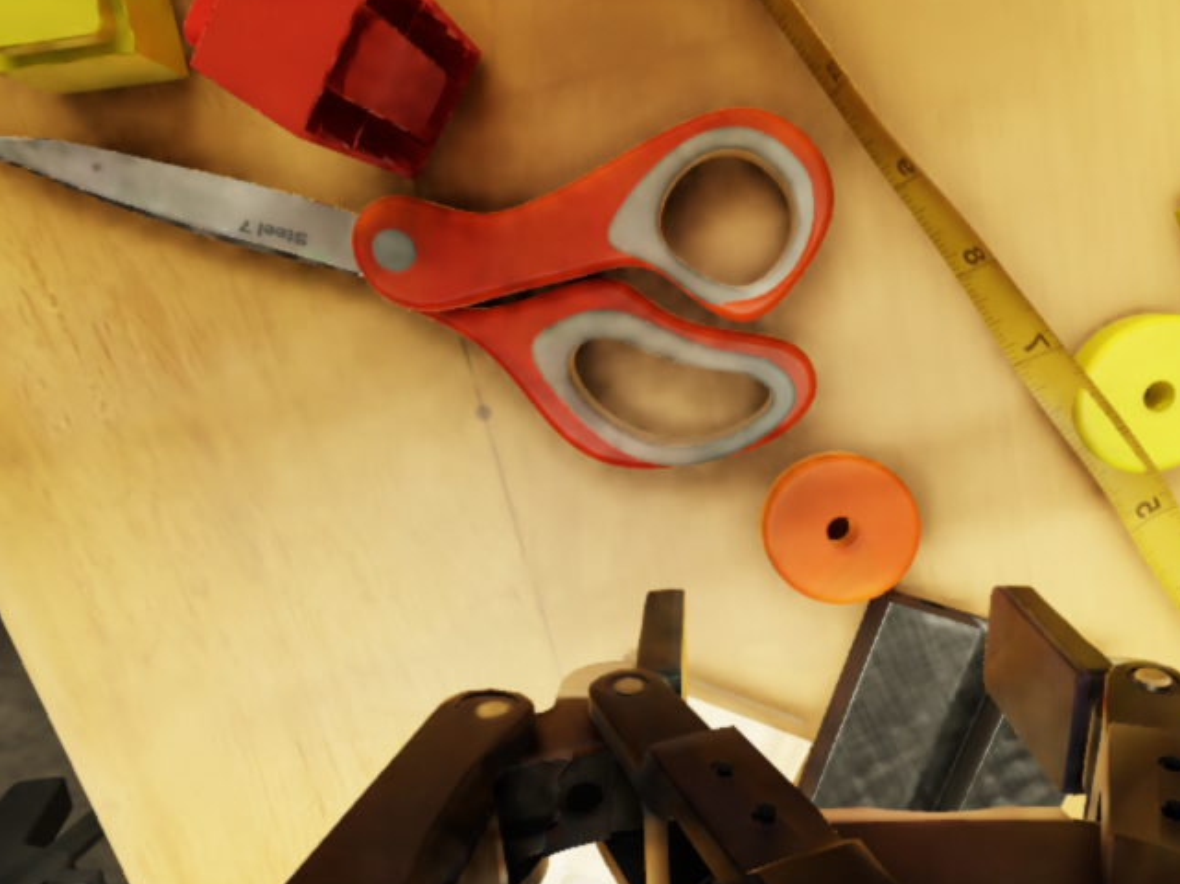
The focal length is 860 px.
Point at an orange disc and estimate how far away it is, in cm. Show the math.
Position in the image: (790, 538)
Edges: (758, 527), (920, 527)
Size in the image = 920 − 758 = 162 px
Actual size ≈ 3.9 cm
Depth = focal length × actual size / size in the image = 860 × 3.9 / 162 = 20.7 cm
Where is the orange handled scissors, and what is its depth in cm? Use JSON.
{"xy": [536, 348], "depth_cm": 19.8}
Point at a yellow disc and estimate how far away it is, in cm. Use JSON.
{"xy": [1175, 433], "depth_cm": 20.2}
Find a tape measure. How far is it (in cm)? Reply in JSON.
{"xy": [996, 306], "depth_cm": 19.9}
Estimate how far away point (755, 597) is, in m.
0.226
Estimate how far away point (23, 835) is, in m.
0.419
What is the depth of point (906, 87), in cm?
19.2
